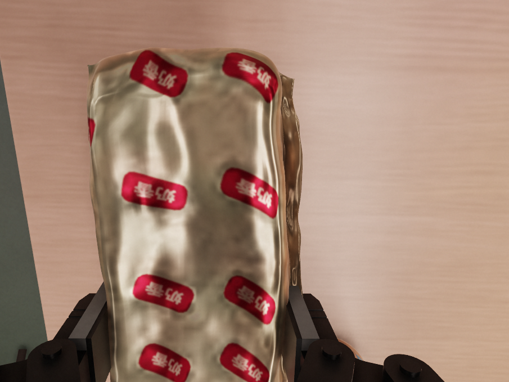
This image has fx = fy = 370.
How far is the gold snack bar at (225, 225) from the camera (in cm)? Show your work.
Real size ≈ 6.8 cm
Edge pixels: (95, 226), (299, 225)
Size in the image = sqrt((299 - 95)^2 + (226 - 225)^2) = 204 px
Depth = focal length * real size / size in the image = 370 * 6.8 / 204 = 12.3 cm
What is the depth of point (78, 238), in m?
0.23
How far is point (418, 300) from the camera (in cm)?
24.7
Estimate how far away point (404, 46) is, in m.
0.21
